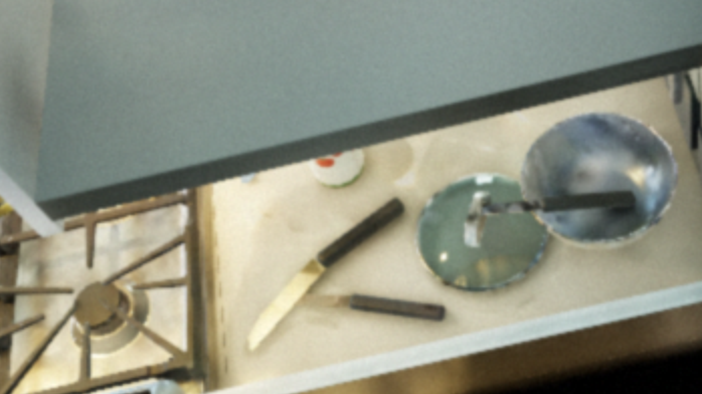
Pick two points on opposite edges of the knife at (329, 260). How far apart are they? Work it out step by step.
True size ≈ 26.5 cm
Opposite edges: (247, 336), (398, 198)
Apparent size = √((398 − 247)² + (336 − 198)²) = 205 px
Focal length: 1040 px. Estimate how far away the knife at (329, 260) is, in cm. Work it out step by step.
Distance = focal length × true size / apparent size = 1040 × 26.5 / 205 = 134.4 cm
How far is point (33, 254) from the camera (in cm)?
151.2
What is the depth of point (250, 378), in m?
1.307
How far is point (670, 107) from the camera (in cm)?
142.5
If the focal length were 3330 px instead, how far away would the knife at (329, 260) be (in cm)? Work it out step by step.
Distance = focal length × true size / apparent size = 3330 × 26.5 / 205 = 430.5 cm
